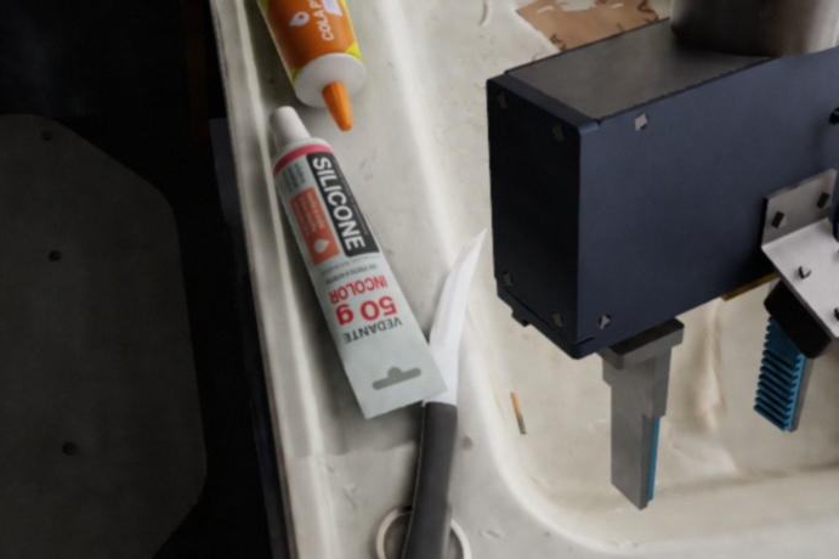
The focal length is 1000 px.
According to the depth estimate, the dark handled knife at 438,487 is 42cm from the camera.
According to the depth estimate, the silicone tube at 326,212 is 45cm from the camera.
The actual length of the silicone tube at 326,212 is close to 13cm.
